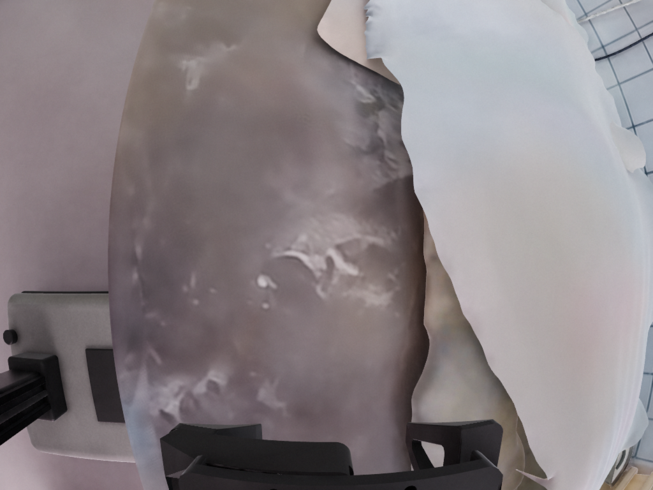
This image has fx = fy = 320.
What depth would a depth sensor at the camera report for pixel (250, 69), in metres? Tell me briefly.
It's about 0.245 m away.

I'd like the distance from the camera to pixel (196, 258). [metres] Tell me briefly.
Estimated at 0.214 m.

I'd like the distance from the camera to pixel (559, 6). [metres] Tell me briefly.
Pixel (559, 6) sits about 0.317 m away.

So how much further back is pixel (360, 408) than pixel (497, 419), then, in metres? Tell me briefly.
Pixel (360, 408) sits 0.059 m further back.

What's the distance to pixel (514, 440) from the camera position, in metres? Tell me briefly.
I'd estimate 0.177 m.

